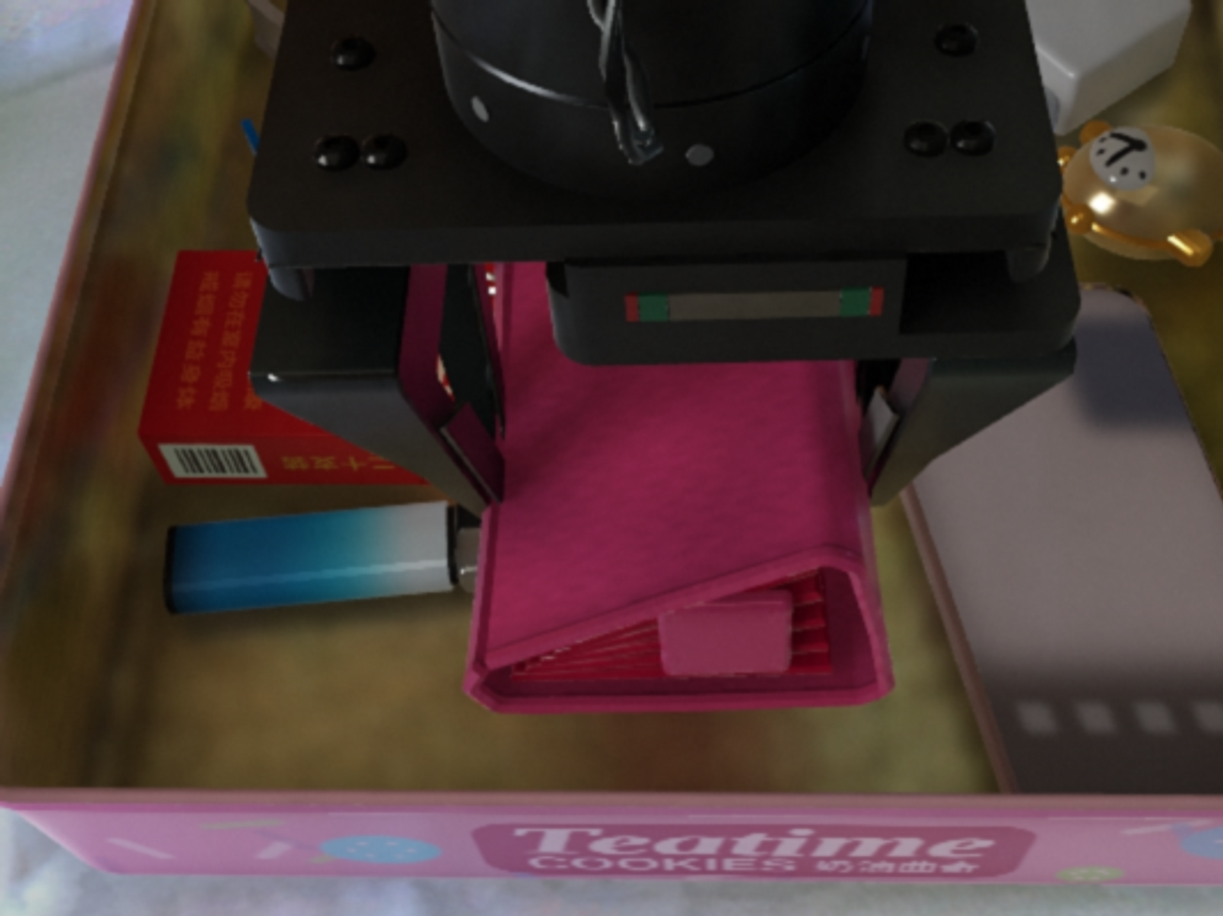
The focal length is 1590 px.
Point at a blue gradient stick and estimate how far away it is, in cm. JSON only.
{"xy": [411, 545], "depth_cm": 36.7}
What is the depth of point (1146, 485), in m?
0.380
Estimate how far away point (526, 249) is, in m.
0.198
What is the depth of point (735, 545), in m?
0.242
